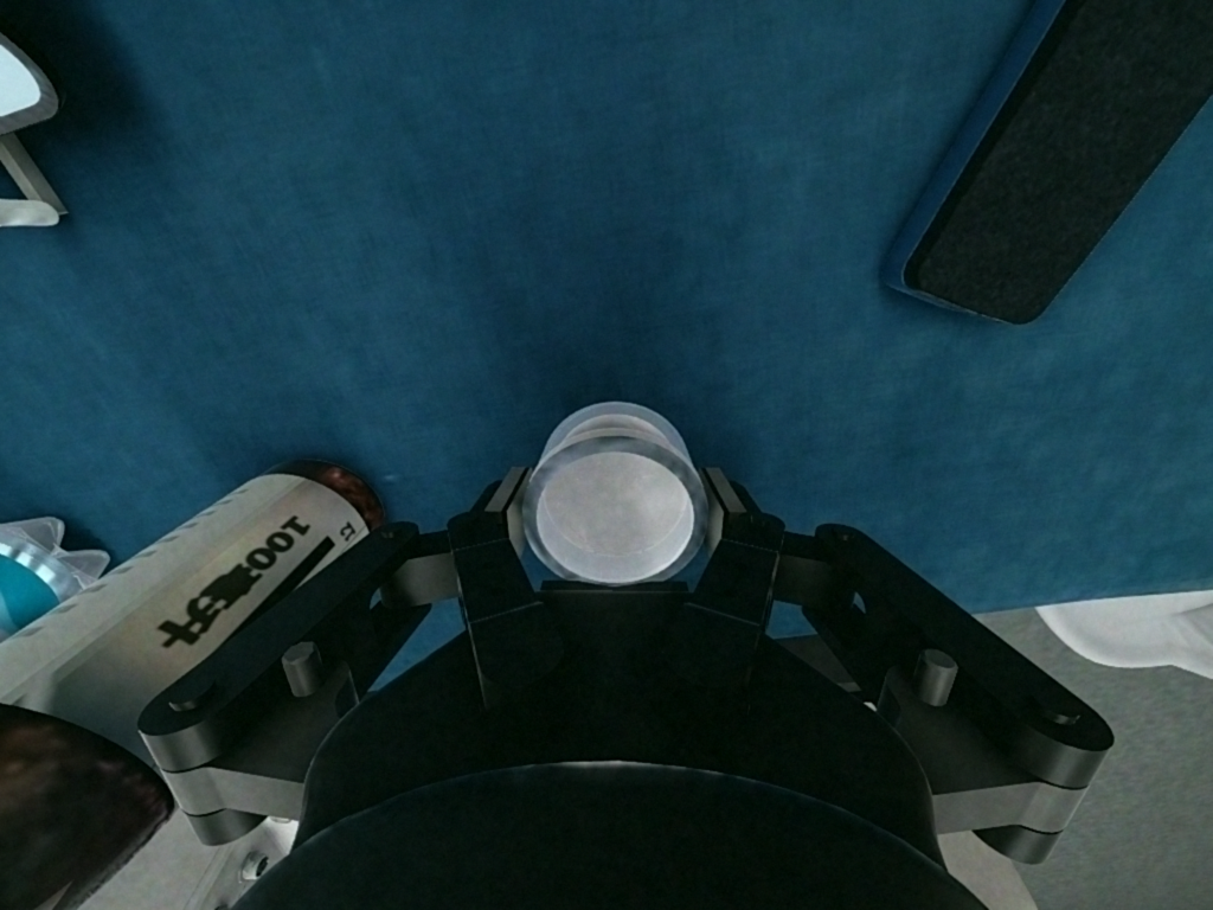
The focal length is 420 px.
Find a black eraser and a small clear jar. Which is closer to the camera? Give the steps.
Black eraser: pixel (1071, 72), depth ≈ 12.4 cm
Small clear jar: pixel (566, 430), depth ≈ 14.6 cm
Depths: 12.4 < 14.6
Answer: black eraser
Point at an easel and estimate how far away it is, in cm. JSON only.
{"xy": [11, 213], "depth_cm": 14.7}
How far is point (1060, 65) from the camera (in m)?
0.123
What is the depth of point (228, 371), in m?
0.192
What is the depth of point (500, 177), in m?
0.157
